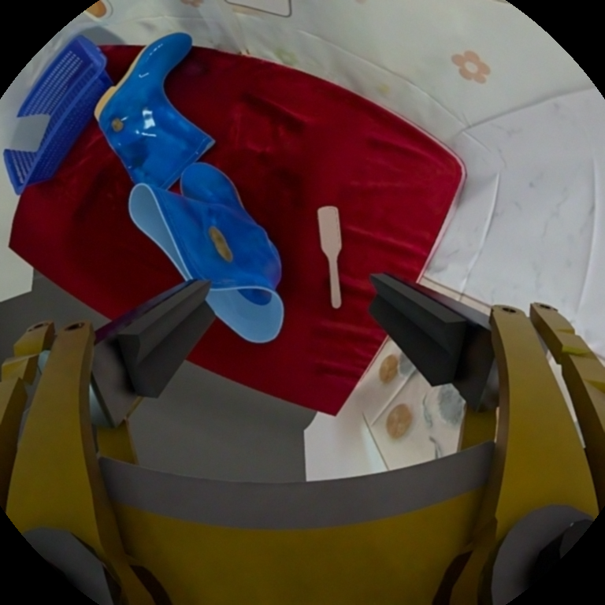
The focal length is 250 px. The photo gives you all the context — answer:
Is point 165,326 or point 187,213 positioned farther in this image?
point 187,213

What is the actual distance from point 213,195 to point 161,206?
20.4 centimetres

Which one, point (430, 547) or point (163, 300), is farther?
point (163, 300)

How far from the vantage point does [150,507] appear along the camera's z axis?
0.014 m

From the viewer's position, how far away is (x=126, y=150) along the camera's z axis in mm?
321

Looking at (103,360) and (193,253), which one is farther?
(193,253)

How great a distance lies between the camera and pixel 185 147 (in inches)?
13.76

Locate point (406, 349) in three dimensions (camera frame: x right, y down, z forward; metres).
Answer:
(0.036, 0.016, 0.081)

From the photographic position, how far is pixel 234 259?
248 millimetres

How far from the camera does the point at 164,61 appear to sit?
25.8 cm

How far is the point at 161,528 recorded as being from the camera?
0.041ft

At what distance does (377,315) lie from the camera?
0.368 ft

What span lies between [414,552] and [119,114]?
1.842 ft

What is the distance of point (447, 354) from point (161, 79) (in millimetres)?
573

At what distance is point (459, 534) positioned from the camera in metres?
0.011

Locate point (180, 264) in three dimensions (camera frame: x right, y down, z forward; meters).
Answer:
(-0.089, -0.028, 0.167)

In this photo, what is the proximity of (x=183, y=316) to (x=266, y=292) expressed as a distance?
232 millimetres

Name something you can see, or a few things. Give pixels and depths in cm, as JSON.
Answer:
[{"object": "blue garden boot", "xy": [191, 213], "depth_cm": 20.7}, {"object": "blue plastic basket", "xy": [56, 159], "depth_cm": 30.6}, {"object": "pink brush", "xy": [334, 244], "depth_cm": 40.3}]
